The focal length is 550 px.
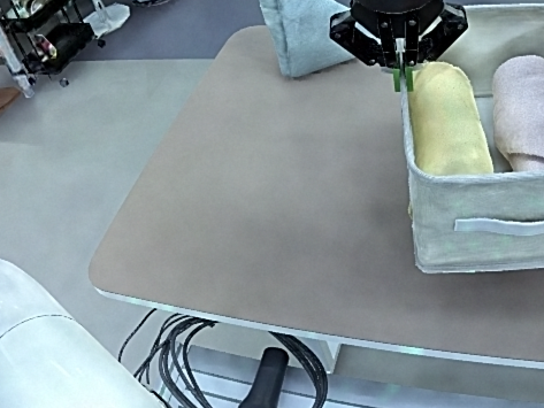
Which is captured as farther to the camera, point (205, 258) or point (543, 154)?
point (205, 258)

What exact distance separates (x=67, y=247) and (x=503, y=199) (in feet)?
6.22

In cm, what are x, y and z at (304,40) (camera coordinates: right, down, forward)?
(4.7, -25.6, 84.3)

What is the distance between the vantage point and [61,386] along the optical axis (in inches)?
12.76

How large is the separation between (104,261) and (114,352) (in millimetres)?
1073

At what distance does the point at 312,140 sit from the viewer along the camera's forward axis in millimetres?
801

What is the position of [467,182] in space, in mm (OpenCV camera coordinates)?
(159, -18, 432)

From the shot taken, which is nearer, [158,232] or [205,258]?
[205,258]

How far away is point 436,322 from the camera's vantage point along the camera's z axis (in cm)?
57.2

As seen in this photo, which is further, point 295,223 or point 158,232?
point 158,232

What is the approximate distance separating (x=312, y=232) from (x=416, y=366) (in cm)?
91.8

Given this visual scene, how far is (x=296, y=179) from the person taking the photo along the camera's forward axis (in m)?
0.76

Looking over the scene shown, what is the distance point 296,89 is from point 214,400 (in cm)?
49.8

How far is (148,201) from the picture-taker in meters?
0.80

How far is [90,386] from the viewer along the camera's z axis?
1.080ft

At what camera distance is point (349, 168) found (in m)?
0.75

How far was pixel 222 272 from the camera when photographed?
26.96 inches

